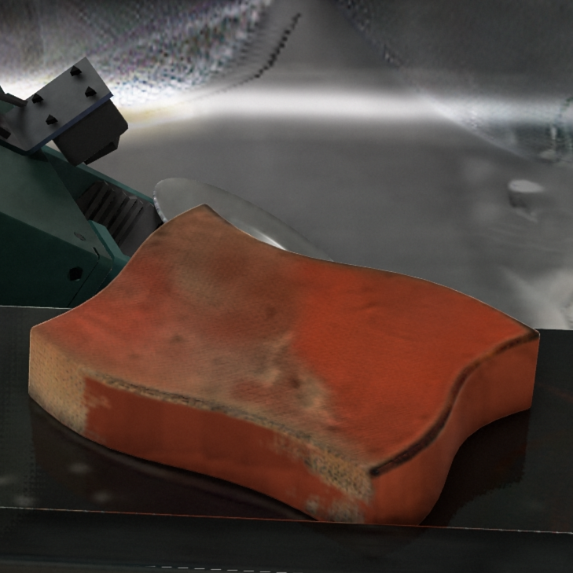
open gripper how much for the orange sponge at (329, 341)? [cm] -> 10.7 cm.
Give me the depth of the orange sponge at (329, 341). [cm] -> 57.7 cm.
